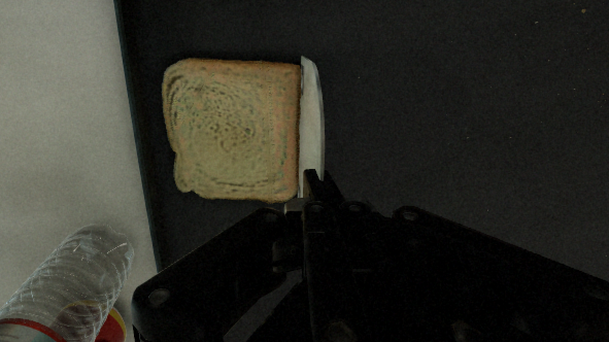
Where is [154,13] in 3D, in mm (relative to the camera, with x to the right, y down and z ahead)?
(-107, -110, 190)

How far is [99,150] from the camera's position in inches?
9.08

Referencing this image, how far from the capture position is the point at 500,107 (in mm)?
249

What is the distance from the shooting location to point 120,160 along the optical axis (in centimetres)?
23.6

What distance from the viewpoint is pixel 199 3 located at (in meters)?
0.192

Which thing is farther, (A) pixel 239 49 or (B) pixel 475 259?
(A) pixel 239 49

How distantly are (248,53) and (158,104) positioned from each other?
3.11 inches

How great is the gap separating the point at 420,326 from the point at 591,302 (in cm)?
4.5

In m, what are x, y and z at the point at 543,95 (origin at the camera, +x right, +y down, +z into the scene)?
(0.162, -0.058, 0.249)

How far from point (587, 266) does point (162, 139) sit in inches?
14.26

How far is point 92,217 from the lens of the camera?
255 mm

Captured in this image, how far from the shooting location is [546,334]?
96 millimetres

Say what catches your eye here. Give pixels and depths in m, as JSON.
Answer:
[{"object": "bread slice", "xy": [230, 160], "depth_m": 0.232}, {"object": "white dough scraper", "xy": [310, 152], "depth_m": 0.181}]

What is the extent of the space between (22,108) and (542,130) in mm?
394

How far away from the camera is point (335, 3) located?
0.204 m

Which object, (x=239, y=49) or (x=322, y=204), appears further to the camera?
(x=239, y=49)

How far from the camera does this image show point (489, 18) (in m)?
0.221
